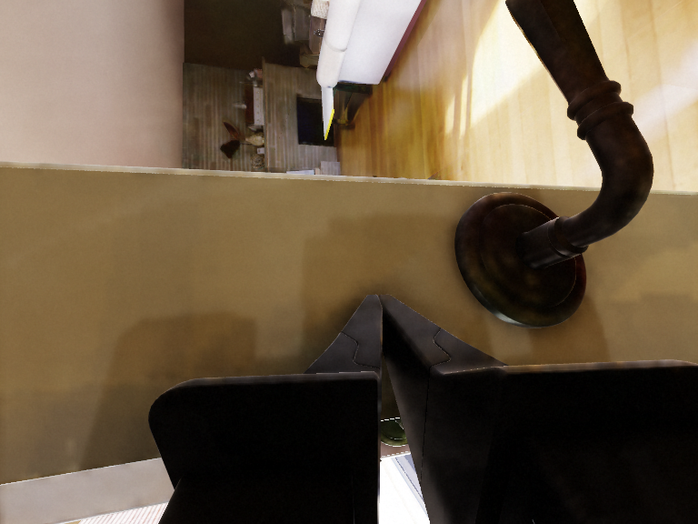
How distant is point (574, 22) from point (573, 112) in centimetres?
3.2

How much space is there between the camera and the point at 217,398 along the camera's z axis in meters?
0.034

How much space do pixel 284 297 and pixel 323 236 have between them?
0.030m

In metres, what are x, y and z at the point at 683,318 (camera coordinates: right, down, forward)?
(0.177, 0.030, 0.151)

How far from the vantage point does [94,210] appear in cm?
10.5

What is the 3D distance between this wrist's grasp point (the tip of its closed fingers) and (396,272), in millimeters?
21

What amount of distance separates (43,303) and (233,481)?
0.332ft

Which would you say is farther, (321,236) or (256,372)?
(321,236)

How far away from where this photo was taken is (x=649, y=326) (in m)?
0.144

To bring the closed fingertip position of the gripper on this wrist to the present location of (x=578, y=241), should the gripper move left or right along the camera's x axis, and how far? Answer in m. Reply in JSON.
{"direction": "right", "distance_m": 0.076}

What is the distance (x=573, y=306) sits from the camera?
129 millimetres

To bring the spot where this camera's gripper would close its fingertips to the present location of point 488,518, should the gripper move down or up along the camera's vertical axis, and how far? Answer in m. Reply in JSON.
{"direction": "down", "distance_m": 0.021}

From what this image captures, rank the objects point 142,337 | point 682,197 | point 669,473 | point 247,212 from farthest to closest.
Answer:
point 682,197 > point 247,212 > point 142,337 > point 669,473

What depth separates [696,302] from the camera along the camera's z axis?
0.515 feet

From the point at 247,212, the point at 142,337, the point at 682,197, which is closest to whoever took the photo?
the point at 142,337

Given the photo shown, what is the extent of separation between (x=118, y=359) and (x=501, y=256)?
15.1 cm

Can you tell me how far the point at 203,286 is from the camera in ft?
0.342

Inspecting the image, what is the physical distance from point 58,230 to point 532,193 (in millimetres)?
212

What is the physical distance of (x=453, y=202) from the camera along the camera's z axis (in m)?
0.142

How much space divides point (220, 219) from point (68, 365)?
6.6 centimetres

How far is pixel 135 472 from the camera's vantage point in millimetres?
239

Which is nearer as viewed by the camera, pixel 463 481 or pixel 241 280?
pixel 463 481

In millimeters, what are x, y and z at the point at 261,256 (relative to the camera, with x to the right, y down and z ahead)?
(-35, -2, 112)

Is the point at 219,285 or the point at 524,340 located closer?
the point at 219,285

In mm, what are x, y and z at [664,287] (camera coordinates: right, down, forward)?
(173, 14, 155)

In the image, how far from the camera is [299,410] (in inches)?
1.38

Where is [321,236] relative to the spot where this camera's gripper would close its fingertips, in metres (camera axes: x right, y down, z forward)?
(-0.023, -0.029, 0.011)
